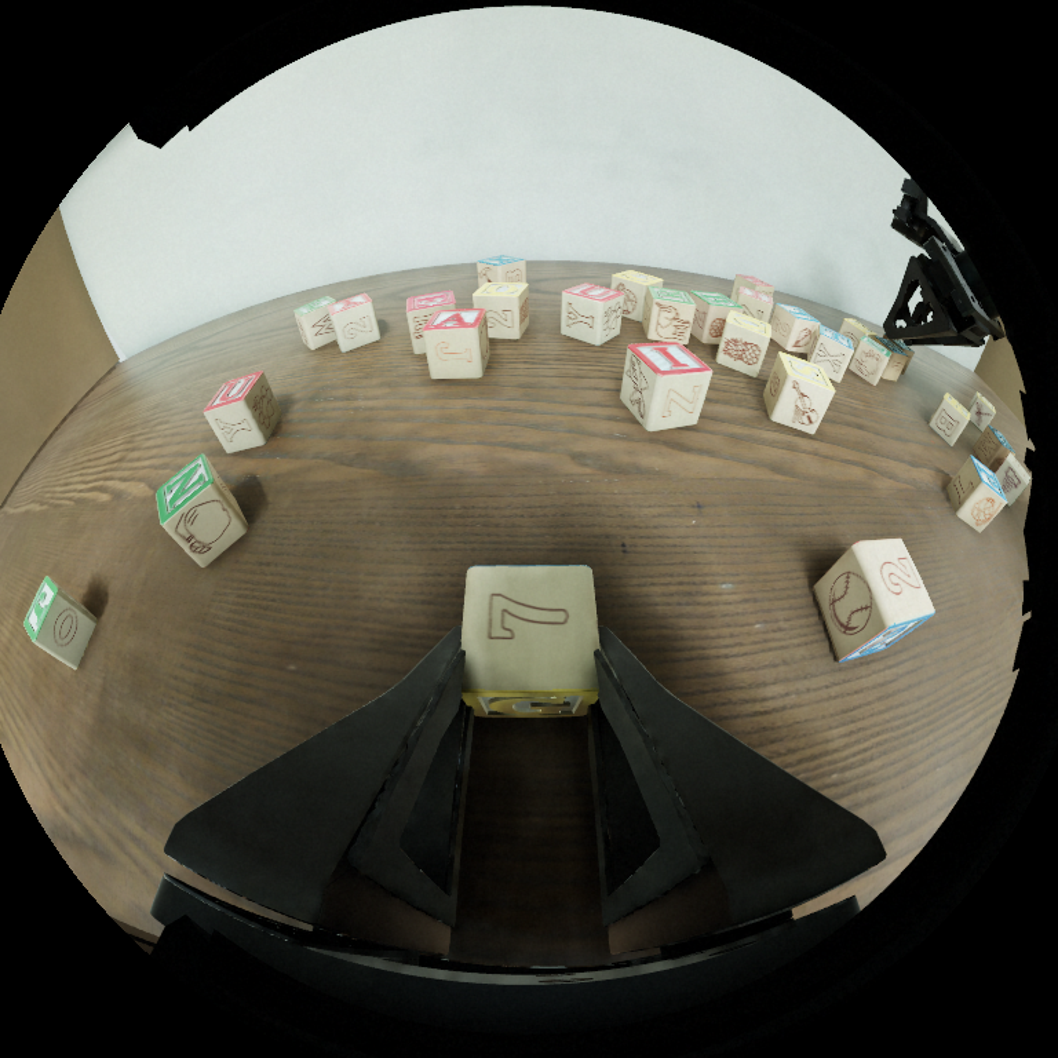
To pick up the block seen at (553, 613), how wide is it across (centimeters)? Reply in plain English.
Approximately 2.9cm.
Give an estimate of the distance between the number block seen at (857, 593) and the letter block seen at (970, 500). Report lengths in centimeters. Reply in plain English.
~16.8cm
Which is further off, the letter block seen at (970, 500) or the block seen at (553, 613)? Reply in plain English.
The letter block is farther.
